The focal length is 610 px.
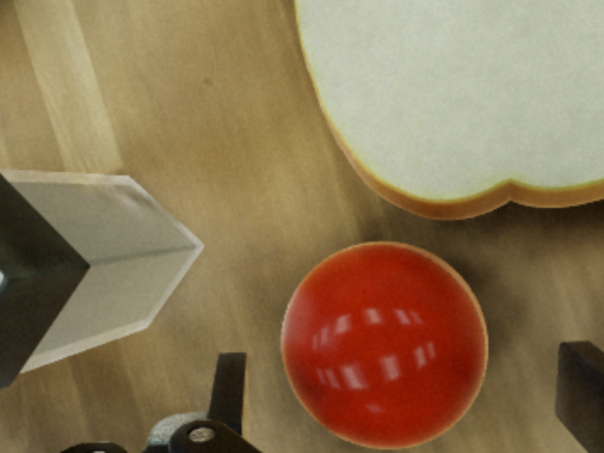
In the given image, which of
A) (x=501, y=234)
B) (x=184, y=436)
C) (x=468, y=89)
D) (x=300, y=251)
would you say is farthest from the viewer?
(x=300, y=251)

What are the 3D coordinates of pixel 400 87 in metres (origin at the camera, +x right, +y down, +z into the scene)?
(0.025, -0.036, 0.159)

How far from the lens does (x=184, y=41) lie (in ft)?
0.735

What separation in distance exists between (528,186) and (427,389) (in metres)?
0.055

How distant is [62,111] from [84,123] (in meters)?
0.012

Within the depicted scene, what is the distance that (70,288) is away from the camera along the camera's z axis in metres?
0.157

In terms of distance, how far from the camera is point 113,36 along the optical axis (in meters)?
0.234

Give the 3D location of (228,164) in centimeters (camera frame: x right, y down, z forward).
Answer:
(-2.7, -2.3, 22.0)

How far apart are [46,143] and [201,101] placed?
0.073m

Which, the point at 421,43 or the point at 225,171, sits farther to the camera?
the point at 225,171

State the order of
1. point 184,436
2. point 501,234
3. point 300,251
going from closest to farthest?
point 184,436 → point 501,234 → point 300,251

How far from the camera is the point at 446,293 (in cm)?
15.7

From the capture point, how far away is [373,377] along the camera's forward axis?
0.495 feet

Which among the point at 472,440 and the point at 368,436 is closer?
the point at 368,436

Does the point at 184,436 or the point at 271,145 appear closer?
the point at 184,436

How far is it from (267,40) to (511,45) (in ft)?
0.300

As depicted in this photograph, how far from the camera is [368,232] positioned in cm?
20.5

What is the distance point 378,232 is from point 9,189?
114mm

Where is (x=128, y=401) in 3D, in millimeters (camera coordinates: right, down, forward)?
(-70, 70, 239)

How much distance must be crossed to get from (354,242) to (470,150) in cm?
6.3

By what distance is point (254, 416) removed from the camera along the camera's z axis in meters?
0.222

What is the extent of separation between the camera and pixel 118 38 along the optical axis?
0.765 feet

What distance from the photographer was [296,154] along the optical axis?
0.212 metres
